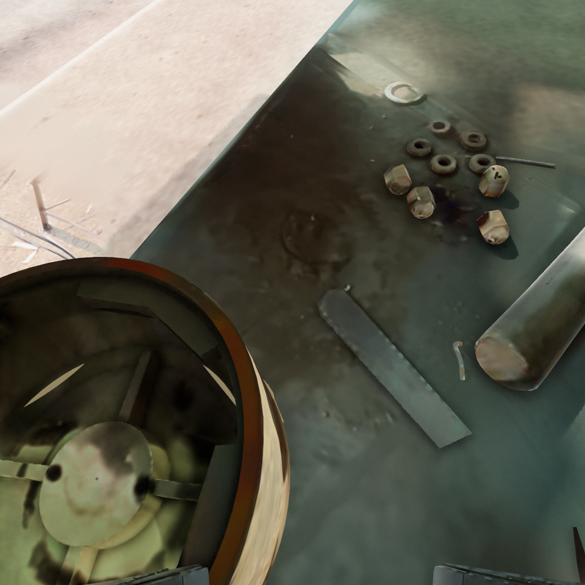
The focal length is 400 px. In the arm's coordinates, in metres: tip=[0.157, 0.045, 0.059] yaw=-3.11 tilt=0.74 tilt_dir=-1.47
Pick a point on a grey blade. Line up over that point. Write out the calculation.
Grey blade: at (364, 328)
Where the gripper would land: (336, 548)
Gap right in the image ≈ 0.022 m
Gap up in the image ≈ 0.113 m
Image right, in the arm's axes = (cos(yaw), sin(yaw)) = (cos(-3.11), sin(-3.11)) = (-1.000, -0.032)
Image up, in the arm's axes = (-sin(yaw), cos(yaw)) = (0.032, -1.000)
Move = gap right × image right + gap up × image up = 0.022 × (-1.000, -0.032) + 0.113 × (0.032, -1.000) = (-0.018, -0.114) m
Target = tip + move = (0.157, 0.045) + (-0.018, -0.114) = (0.139, -0.069) m
Distance to move = √((-0.018)² + (-0.114)²) = 0.115 m
Lined up to begin with (within 0.02 m)? 0.115 ≥ 0.02, so no
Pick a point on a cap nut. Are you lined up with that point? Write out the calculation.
Cap nut: at (420, 207)
Where the gripper would land: (336, 548)
Gap right in the image ≈ 0.066 m
Gap up in the image ≈ 0.201 m
Image right, in the arm's axes = (cos(yaw), sin(yaw)) = (cos(-3.11), sin(-3.11)) = (-1.000, -0.032)
Image up, in the arm's axes = (-sin(yaw), cos(yaw)) = (0.032, -1.000)
Move = gap right × image right + gap up × image up = 0.066 × (-1.000, -0.032) + 0.201 × (0.032, -1.000) = (-0.060, -0.203) m
Target = tip + move = (0.157, 0.045) + (-0.060, -0.203) = (0.097, -0.158) m
Distance to move = √((-0.060)² + (-0.203)²) = 0.212 m
Lined up (within 0.02 m)? 0.212 ≥ 0.02, so no
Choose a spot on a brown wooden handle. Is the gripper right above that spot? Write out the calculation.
Brown wooden handle: at (512, 351)
Where the gripper would land: (336, 548)
Gap right in the image ≈ 0.092 m
Gap up in the image ≈ 0.081 m
Image right, in the arm's axes = (cos(yaw), sin(yaw)) = (cos(-3.11), sin(-3.11)) = (-1.000, -0.032)
Image up, in the arm's axes = (-sin(yaw), cos(yaw)) = (0.032, -1.000)
Move = gap right × image right + gap up × image up = 0.092 × (-1.000, -0.032) + 0.081 × (0.032, -1.000) = (-0.089, -0.084) m
Target = tip + move = (0.157, 0.045) + (-0.089, -0.084) = (0.068, -0.039) m
Distance to move = √((-0.089)² + (-0.084)²) = 0.122 m
Lined up (within 0.02 m)? 0.122 ≥ 0.02, so no
